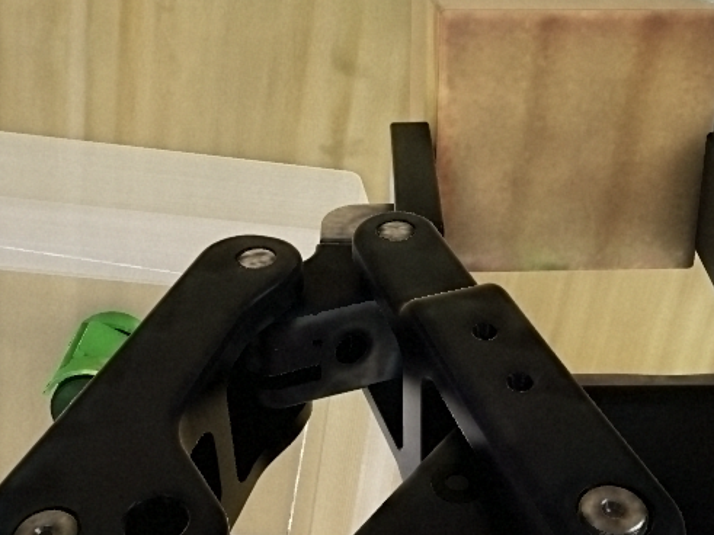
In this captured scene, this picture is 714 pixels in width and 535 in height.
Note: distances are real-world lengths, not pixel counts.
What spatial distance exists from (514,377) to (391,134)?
7.6cm

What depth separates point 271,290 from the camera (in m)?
0.115

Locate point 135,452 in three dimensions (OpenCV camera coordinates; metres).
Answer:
(-0.021, 0.018, 0.092)

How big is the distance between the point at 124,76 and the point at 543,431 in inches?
12.13

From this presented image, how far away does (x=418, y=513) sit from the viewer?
85 mm

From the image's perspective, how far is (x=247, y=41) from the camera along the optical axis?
1.171 ft

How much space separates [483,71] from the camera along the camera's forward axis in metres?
0.150

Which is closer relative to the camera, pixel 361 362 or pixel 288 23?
pixel 361 362

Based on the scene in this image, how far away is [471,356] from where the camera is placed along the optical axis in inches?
3.70

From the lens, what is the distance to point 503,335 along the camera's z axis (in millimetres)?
97

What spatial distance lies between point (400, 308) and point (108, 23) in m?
0.280

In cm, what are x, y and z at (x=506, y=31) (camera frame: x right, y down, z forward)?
(2.4, -3.8, 14.7)

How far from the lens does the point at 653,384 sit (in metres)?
0.100

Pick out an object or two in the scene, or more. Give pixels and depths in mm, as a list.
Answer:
- wooden cube [586, 106]: 153 mm

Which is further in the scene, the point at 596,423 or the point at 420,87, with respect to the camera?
the point at 420,87

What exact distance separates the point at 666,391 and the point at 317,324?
0.149ft

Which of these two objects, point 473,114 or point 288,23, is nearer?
point 473,114

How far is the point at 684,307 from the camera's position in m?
0.415
